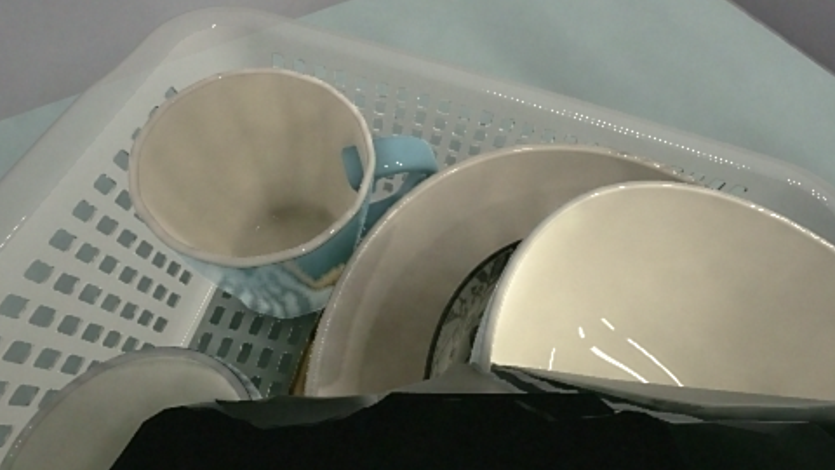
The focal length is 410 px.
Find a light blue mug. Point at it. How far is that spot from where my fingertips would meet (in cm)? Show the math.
Where the fingertips would meet: pixel (480, 358), depth ≈ 7.9 cm
Light blue mug: pixel (279, 147), depth ≈ 20.3 cm
Ahead = object depth − fingertip depth = 20.3 − 7.9 = 12.4 cm
Right of the fingertips ≈ -8.3 cm
Down from the fingertips ≈ -5.3 cm
Total distance = √(ahead² + right² + down²) = √(12.4² + (-8.3)² + (-5.3)²) = 15.8 cm
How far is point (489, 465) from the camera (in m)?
0.026
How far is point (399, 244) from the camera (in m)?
0.168
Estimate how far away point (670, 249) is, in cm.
12.4
